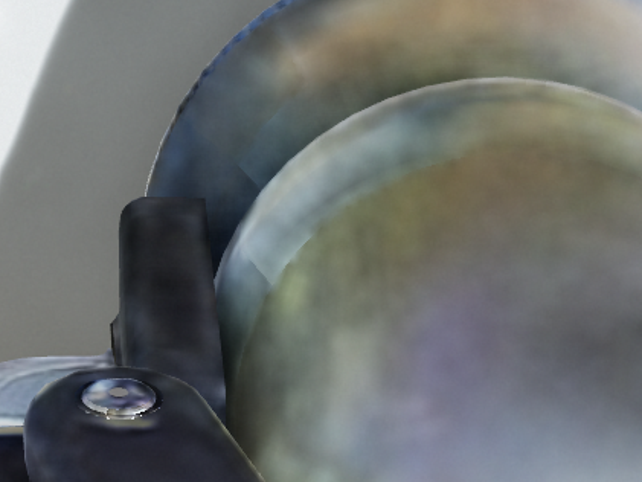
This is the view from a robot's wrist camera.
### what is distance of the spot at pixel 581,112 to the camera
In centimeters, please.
Maybe 14.5 cm.

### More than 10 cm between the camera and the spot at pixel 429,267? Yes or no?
Yes

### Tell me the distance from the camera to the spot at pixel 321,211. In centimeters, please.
It's about 14.4 cm away.

